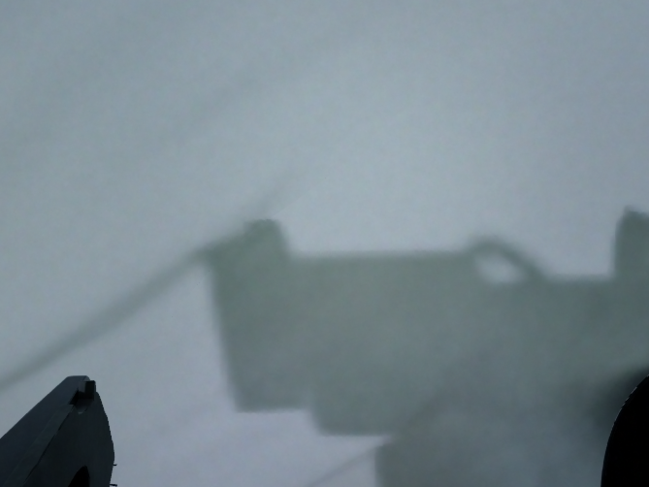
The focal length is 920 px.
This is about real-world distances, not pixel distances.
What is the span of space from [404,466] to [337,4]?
0.212 m

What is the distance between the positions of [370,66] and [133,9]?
5.2cm

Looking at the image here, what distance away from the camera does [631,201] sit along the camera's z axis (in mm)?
245

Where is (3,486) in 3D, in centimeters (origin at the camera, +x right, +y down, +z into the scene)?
(-3.6, 2.7, 10.6)

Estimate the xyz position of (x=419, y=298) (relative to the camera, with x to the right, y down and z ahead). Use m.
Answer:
(0.028, 0.016, 0.271)

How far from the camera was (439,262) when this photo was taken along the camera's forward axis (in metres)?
0.260

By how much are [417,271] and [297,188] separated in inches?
1.93

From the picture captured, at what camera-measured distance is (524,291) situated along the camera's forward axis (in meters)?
0.273

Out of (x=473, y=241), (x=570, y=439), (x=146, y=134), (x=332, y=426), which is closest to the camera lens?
(x=146, y=134)

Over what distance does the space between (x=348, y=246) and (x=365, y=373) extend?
0.061 metres

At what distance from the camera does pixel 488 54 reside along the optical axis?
8.03 inches

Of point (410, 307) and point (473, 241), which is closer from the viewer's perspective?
point (473, 241)

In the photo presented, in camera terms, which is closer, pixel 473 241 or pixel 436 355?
pixel 473 241

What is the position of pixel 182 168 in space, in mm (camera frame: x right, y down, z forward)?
(-34, -18, 224)

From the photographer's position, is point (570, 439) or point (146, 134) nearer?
point (146, 134)

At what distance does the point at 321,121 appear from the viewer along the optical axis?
216 mm

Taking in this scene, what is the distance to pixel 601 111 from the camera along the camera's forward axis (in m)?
0.219

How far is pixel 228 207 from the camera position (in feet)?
0.761

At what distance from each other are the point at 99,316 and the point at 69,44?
86 millimetres

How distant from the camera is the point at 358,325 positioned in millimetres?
278

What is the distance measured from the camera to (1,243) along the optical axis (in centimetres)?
23.1

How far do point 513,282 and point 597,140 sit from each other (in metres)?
0.059

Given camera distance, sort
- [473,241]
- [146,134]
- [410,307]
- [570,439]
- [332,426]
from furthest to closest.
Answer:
[570,439], [332,426], [410,307], [473,241], [146,134]
